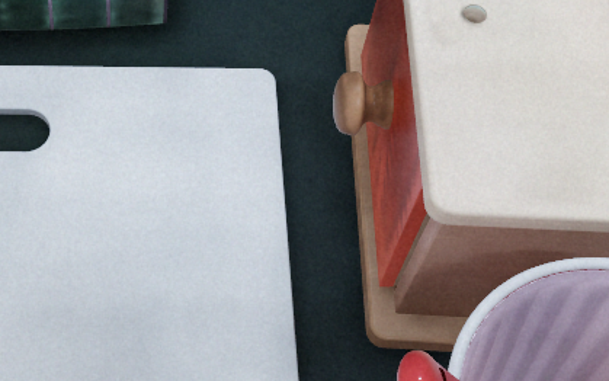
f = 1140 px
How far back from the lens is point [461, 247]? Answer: Roughly 40.0 cm.
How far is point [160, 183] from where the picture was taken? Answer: Roughly 46.7 cm.
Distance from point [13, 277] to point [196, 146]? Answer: Roughly 9.5 cm.
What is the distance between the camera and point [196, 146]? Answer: Roughly 47.8 cm.
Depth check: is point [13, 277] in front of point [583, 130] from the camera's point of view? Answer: No.
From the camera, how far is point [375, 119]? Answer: Roughly 43.6 cm.
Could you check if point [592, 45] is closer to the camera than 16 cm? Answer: No.
